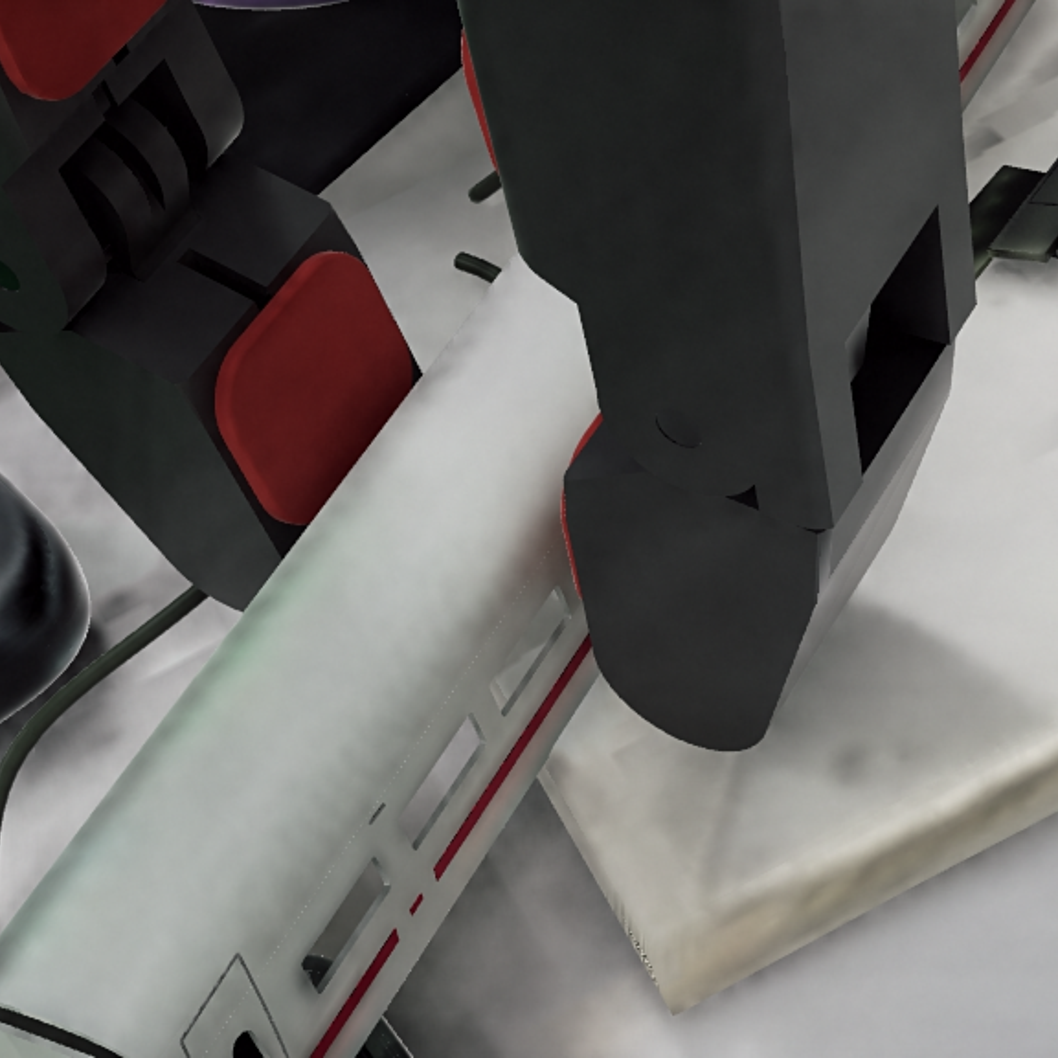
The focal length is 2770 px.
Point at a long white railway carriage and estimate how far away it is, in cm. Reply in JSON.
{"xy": [303, 715], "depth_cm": 34.1}
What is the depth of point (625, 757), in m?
0.372
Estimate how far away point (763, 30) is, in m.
0.260
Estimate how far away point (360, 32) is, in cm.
50.7
